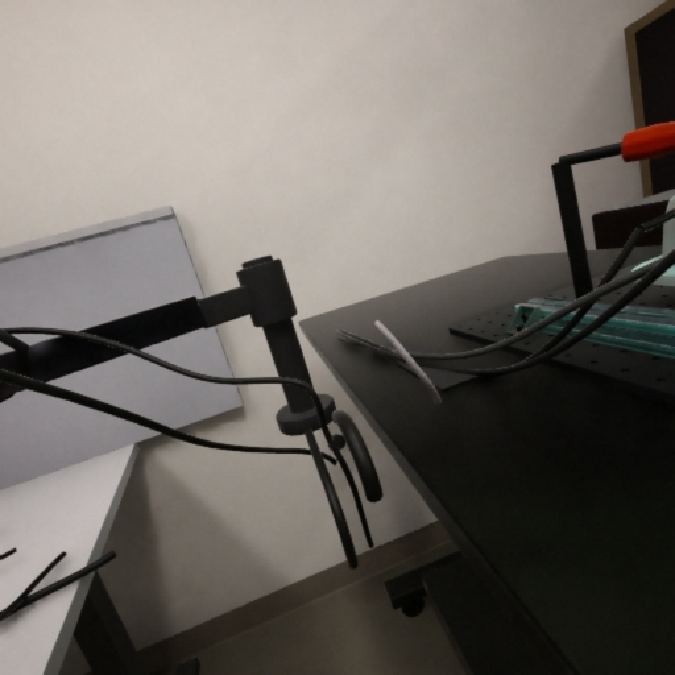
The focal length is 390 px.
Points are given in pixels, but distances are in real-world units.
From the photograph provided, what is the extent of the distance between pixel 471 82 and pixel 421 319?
3.084ft

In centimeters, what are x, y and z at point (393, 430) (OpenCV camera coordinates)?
(4.2, 6.9, 29.4)

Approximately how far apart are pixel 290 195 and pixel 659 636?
3.659ft

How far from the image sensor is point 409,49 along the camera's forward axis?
1.109m

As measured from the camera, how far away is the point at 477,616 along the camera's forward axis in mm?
878

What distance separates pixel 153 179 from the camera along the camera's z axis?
1016 mm

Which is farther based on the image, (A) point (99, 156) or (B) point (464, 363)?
(A) point (99, 156)

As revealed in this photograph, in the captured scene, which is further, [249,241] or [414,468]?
[249,241]

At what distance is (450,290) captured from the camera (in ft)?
2.645

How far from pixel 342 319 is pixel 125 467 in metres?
0.620

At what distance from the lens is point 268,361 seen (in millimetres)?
1153

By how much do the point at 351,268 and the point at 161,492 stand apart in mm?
855

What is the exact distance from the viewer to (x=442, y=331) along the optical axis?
1.711 feet

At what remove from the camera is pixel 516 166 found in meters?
1.234

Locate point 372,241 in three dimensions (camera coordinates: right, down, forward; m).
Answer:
(0.104, -0.284, 1.168)

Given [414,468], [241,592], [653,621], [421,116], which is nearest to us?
[653,621]

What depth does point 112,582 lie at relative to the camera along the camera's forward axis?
1148 millimetres

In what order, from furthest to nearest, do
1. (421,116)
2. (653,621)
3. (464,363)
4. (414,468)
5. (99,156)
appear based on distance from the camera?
1. (421,116)
2. (99,156)
3. (464,363)
4. (414,468)
5. (653,621)

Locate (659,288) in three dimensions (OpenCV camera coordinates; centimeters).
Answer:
(33.8, -5.2, 41.3)

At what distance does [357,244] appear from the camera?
116.0cm

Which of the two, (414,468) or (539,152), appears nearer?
(414,468)

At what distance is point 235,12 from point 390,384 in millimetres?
1111

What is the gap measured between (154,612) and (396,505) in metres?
0.806
